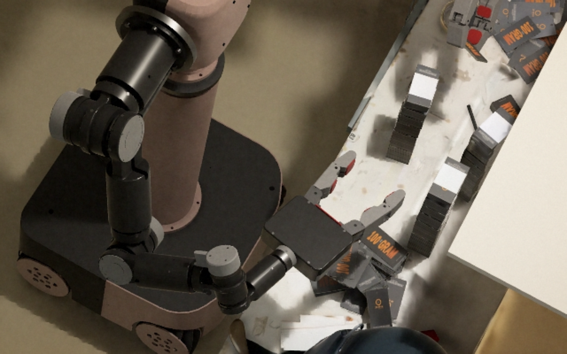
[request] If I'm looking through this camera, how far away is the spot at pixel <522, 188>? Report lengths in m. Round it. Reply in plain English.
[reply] 4.2 m, roughly.
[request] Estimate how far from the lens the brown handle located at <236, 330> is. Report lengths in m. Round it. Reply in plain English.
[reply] The camera is 4.4 m from the brown handle located at <236, 330>.
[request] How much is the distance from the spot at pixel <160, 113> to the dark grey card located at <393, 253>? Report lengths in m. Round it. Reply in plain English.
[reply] I get 0.6 m.
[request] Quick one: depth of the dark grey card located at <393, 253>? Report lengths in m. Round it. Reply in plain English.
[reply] 4.5 m or so.
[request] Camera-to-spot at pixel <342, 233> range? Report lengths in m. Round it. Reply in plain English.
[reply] 4.3 m or so.
